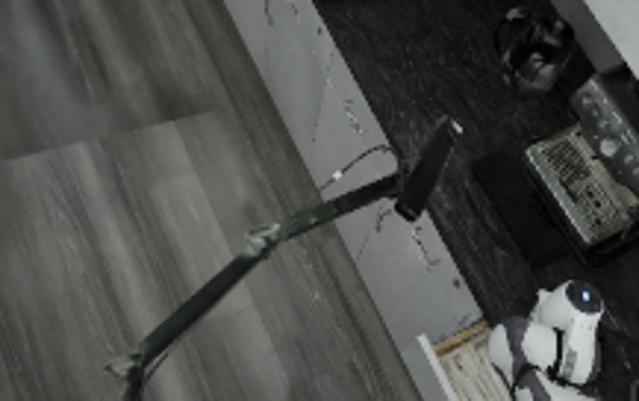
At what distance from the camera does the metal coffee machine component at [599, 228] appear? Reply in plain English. 1.31 meters from the camera.
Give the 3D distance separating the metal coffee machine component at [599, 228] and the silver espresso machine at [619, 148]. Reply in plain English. About 0.26 meters apart.
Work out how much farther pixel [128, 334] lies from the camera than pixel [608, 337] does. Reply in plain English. Close to 0.76 meters.
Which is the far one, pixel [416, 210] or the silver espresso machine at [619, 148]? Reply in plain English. The silver espresso machine at [619, 148] sits farther back.
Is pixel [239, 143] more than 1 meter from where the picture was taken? yes
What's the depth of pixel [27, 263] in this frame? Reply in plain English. Its depth is about 2.10 meters.
